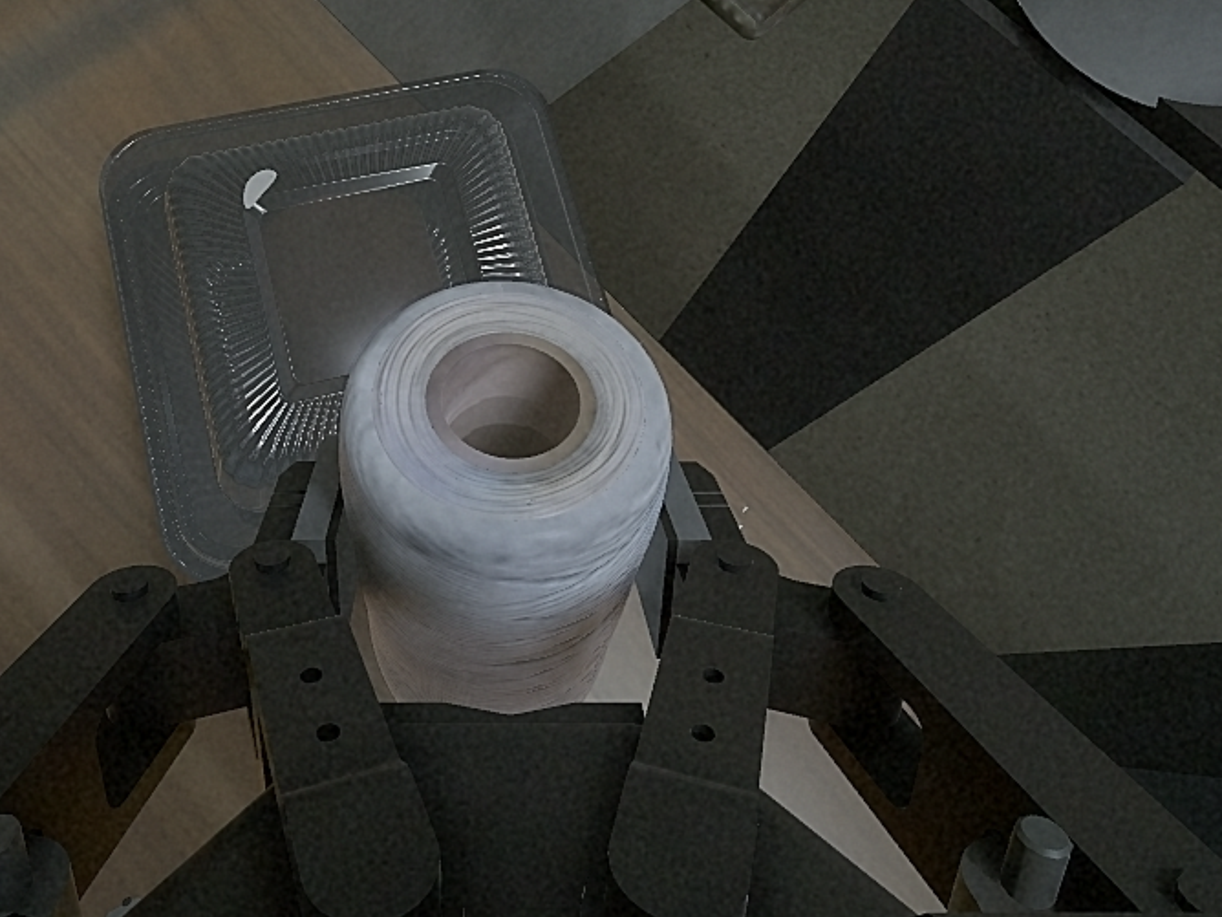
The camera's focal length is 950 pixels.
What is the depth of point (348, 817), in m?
0.086
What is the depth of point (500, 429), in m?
0.160
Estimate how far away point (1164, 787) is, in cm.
73.1
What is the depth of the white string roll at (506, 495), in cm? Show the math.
Real span ≈ 4.5 cm
Opposite edges: (340, 495), (665, 495)
Apparent span = 665 - 340 = 325 px
Distance = focal length × real span / apparent span = 950 × 4.5 / 325 = 13.2 cm
